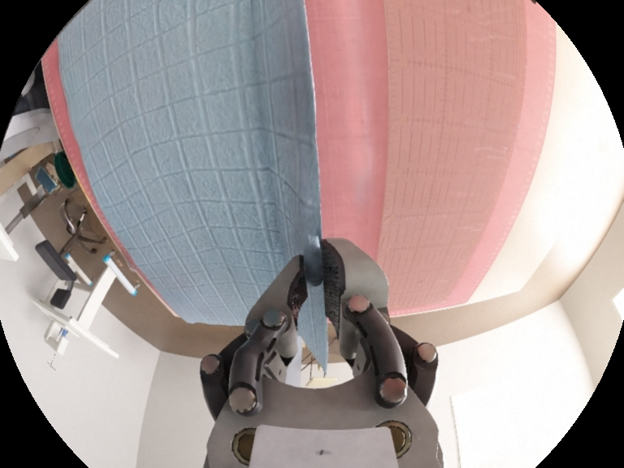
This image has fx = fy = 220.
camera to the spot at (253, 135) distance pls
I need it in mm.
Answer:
152 millimetres
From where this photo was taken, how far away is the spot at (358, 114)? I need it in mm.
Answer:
157 millimetres
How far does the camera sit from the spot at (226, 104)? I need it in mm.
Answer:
138 millimetres
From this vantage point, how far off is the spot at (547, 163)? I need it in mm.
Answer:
161 millimetres
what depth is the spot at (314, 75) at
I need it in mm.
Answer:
138 millimetres
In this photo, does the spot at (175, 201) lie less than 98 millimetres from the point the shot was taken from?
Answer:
no
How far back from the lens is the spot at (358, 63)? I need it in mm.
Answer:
130 millimetres
